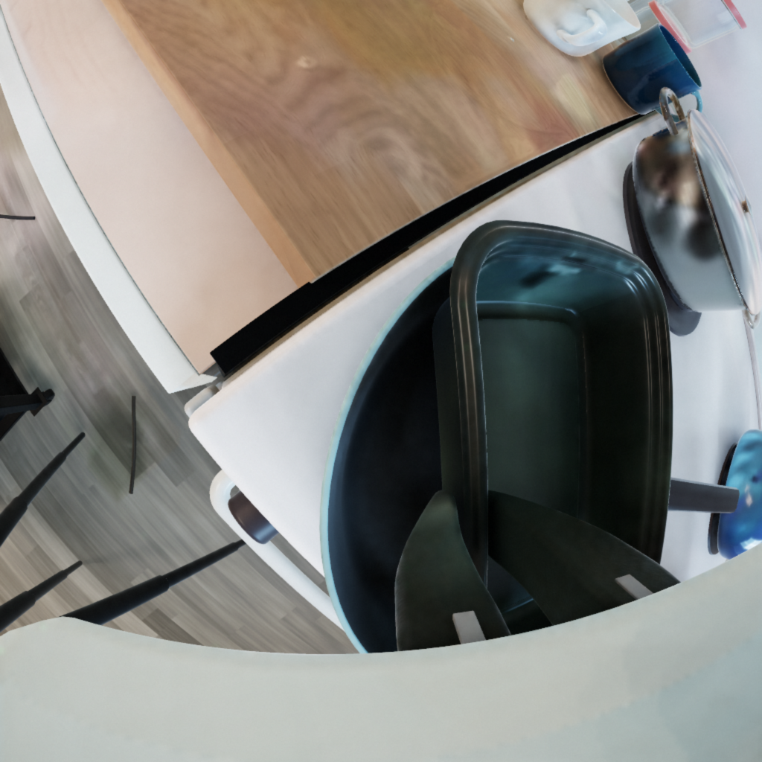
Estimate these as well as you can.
[request] For a student exercise: find the displacement, in the gripper frame, from the fingertips to the steel pot at (699, 245).
[reply] Right: 23.7 centimetres, then up: 16.0 centimetres, then forward: 9.0 centimetres
[request] The pot lid at (733, 237) is the target. How far do I shift sideways and vertically to align?
[reply] Right: 26.7 centimetres, then up: 16.9 centimetres
[request] Along the approach axis only, how far from the fingertips to the pot lid at (733, 237)?
[reply] Approximately 7.0 centimetres
